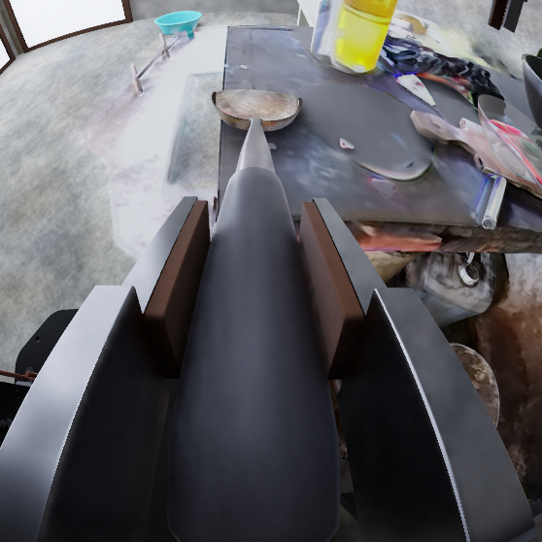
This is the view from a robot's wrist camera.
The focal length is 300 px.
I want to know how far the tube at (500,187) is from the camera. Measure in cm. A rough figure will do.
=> about 28 centimeters
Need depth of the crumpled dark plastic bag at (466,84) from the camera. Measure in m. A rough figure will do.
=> about 0.38 meters
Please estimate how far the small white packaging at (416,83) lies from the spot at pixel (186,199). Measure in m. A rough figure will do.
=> about 0.48 meters
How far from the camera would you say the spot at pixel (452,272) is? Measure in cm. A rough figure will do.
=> about 76 centimeters
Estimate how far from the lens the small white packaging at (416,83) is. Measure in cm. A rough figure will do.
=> about 38 centimeters
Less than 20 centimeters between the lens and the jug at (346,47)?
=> nope
